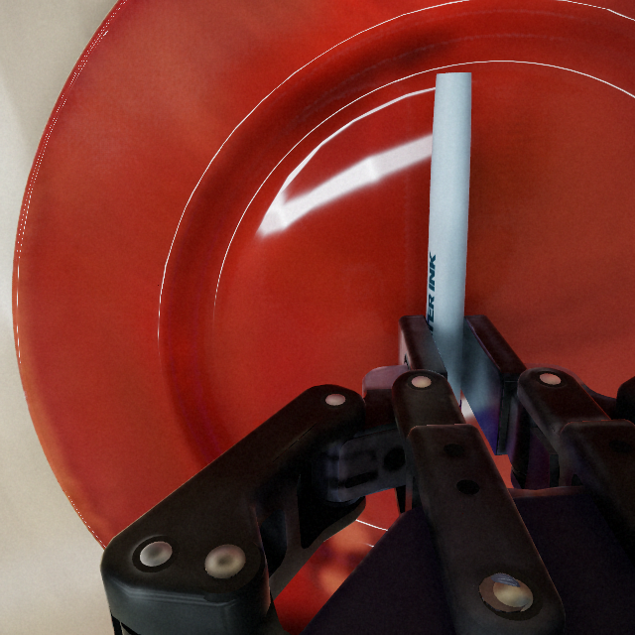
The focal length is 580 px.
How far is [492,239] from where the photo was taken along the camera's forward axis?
0.17 metres

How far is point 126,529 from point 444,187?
0.10 m

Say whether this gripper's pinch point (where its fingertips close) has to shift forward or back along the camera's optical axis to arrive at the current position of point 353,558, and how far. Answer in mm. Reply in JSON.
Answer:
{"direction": "forward", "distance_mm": 43}

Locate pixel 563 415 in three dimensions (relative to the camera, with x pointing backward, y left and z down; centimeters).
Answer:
(-10.7, -4.5, 1.8)

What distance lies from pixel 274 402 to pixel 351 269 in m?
0.05

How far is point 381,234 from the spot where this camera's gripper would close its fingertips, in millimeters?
38

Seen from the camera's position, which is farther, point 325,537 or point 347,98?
point 347,98

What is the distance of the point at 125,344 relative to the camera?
167 mm

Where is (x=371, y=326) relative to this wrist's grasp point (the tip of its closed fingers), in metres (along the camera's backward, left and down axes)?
(-0.016, 0.018, -0.006)

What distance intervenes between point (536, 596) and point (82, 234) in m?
0.13

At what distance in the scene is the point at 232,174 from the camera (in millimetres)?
159

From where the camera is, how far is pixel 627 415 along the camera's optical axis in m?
0.11

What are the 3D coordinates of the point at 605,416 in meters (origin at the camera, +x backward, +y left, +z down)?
(-0.106, -0.053, 0.018)

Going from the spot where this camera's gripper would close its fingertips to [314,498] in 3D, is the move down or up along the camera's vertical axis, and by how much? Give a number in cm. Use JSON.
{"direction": "down", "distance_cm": 2.9}

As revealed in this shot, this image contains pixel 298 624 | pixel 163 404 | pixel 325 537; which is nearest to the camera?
pixel 325 537

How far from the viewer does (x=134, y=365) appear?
170 mm

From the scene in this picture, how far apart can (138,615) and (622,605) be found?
0.06 m

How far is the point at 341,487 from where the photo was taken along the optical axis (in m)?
0.12

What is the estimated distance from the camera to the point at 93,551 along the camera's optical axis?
0.22 metres

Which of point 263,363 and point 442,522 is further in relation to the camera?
point 263,363

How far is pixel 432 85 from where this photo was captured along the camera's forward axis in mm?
158

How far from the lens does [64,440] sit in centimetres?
17.2

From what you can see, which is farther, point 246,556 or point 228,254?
point 228,254

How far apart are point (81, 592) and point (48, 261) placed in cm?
14.3

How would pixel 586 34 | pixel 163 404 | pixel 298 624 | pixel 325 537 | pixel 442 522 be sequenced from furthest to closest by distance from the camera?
pixel 298 624 > pixel 163 404 > pixel 586 34 > pixel 325 537 > pixel 442 522

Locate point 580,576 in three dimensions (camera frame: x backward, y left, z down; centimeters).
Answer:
(-7.5, -3.4, 3.4)

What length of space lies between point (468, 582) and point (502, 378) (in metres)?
0.07
